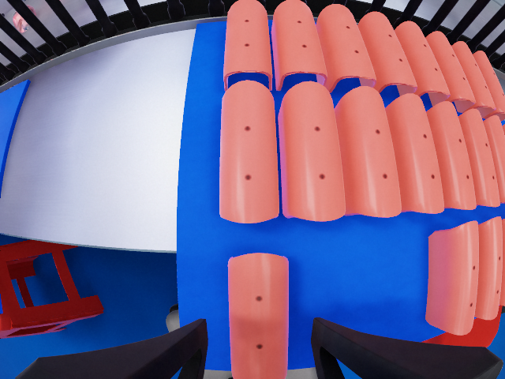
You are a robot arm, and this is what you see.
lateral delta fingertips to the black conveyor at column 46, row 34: Left 232 mm
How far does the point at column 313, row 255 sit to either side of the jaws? Right 33 mm
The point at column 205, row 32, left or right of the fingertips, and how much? Left 43 mm
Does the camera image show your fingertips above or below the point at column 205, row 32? Below
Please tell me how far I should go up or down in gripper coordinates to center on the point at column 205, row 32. Up 192 mm
